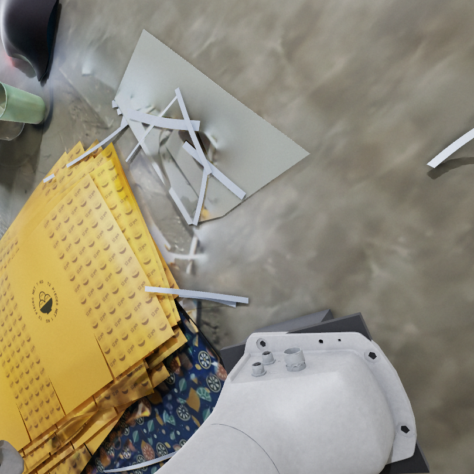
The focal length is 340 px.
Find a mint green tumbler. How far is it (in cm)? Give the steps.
Location: (11, 97)
Edge pixels: (13, 121), (16, 87)
Size in the image = sqrt((16 - 13)^2 + (121 - 87)^2) = 34 px
True size ≈ 8.2 cm
Depth = focal length * true size / size in the image = 340 * 8.2 / 34 = 82.0 cm
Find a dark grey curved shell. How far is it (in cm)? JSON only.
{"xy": [34, 11], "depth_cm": 84.2}
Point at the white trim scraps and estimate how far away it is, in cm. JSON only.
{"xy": [173, 118], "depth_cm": 67.4}
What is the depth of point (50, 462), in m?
0.855
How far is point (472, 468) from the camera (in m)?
0.458
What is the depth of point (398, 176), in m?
0.493
